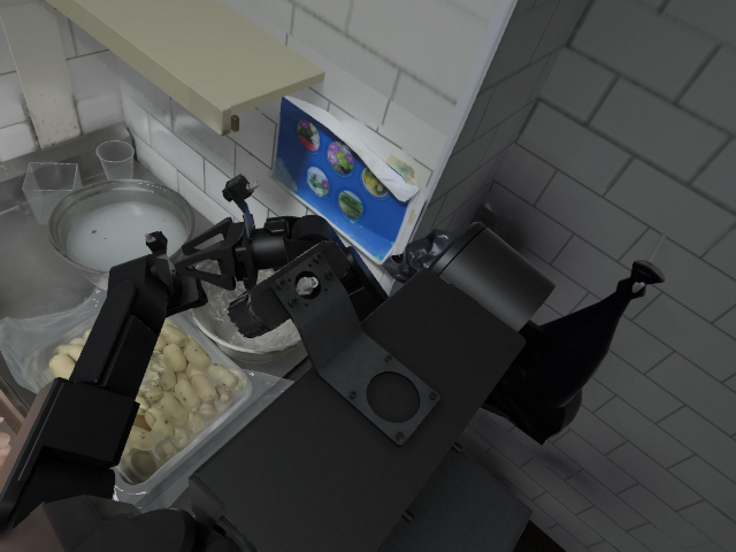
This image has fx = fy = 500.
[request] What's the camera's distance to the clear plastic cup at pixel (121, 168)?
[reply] It's roughly 112.1 centimeters from the lens.
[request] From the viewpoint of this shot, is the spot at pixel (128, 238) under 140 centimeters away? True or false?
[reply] true
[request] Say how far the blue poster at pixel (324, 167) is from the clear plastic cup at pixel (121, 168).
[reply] I get 56.4 centimeters.
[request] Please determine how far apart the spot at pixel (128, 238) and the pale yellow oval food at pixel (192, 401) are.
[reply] 37.5 centimeters
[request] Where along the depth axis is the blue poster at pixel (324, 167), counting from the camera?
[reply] 84.0 centimeters from the camera.
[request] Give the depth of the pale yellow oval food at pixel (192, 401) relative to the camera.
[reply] Approximately 83.9 centimeters.
